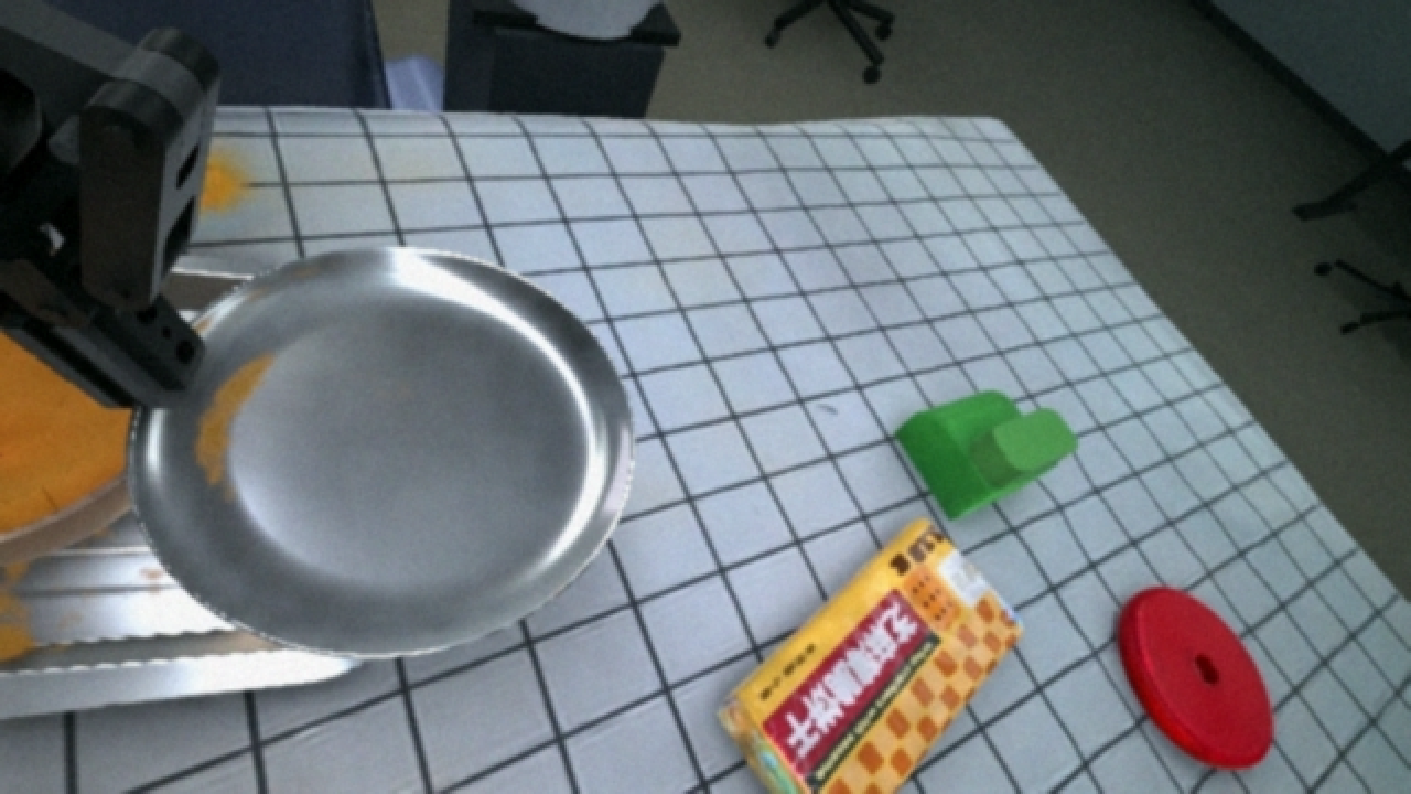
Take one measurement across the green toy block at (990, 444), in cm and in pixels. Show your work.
True span ≈ 6.1 cm
Opposite edges: (962, 399), (1019, 489)
Span in pixels = √((1019 − 962)² + (489 − 399)²) = 107 px
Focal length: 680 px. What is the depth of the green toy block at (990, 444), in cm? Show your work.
Depth = focal length × true span / span in pixels = 680 × 6.1 / 107 = 38.8 cm
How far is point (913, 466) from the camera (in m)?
0.413
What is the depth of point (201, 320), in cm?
20.7
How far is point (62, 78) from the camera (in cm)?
11.5
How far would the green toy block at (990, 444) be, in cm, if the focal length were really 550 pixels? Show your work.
Depth = focal length × true span / span in pixels = 550 × 6.1 / 107 = 31.4 cm
